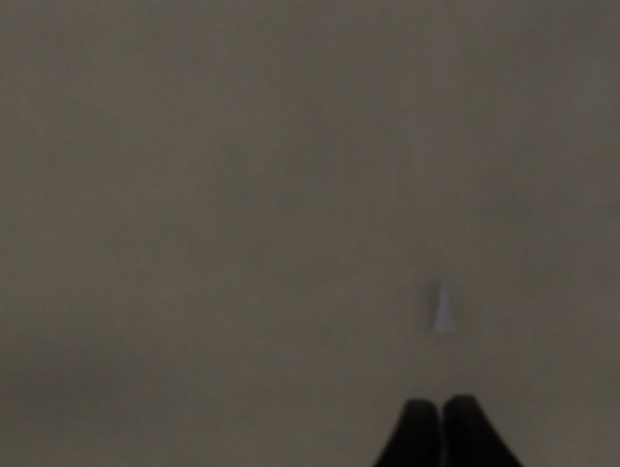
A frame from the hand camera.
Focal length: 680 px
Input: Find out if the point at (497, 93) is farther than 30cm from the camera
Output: nope
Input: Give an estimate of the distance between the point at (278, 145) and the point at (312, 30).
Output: That's roughly 2.7cm.
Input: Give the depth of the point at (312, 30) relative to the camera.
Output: The point at (312, 30) sits about 15.7cm away.
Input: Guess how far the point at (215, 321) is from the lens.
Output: 17.6cm from the camera.
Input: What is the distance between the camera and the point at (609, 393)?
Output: The camera is 16.1cm from the point at (609, 393).
